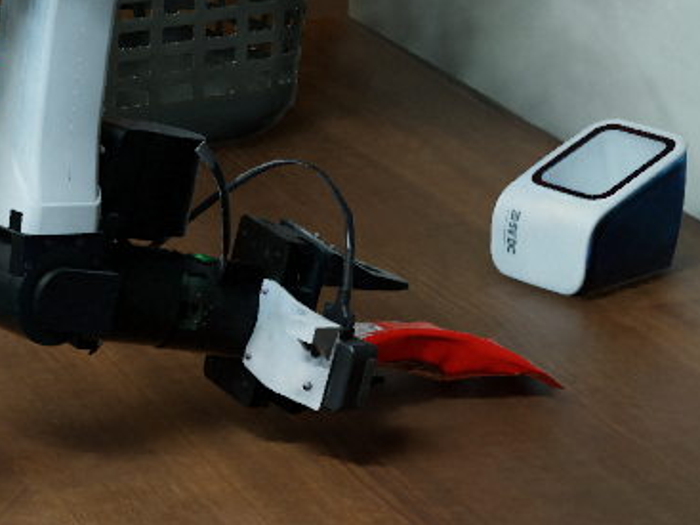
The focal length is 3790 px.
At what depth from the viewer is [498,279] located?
2546mm

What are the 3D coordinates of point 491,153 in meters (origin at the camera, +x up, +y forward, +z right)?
(0.081, 2.845, 0.105)

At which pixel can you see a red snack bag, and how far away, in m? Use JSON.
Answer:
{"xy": [411, 342], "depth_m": 2.269}

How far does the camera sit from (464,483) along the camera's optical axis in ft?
7.137

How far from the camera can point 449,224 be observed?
2668 millimetres

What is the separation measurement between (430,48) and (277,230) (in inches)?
35.93

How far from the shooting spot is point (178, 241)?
2.625 meters

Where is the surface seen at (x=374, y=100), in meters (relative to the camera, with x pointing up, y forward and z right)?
(0.128, 2.993, 0.020)

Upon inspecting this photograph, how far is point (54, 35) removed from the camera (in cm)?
207.3

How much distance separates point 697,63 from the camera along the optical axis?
265.9cm

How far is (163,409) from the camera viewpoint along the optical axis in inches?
90.26

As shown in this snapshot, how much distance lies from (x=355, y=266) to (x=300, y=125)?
28.14 inches

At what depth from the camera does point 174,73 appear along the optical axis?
9.169ft

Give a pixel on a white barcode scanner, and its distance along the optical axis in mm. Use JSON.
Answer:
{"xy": [636, 178], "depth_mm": 2511}
